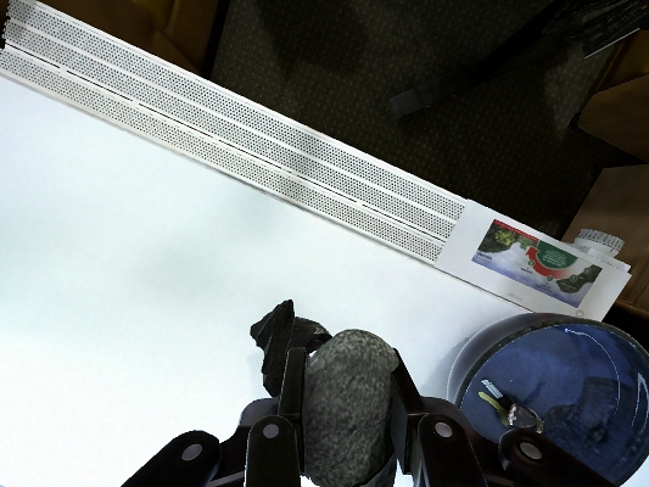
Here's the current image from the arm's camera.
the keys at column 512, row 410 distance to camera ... 297mm
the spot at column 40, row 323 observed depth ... 309mm
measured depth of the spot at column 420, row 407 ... 86mm
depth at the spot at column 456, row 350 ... 315mm
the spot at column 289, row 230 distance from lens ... 292mm
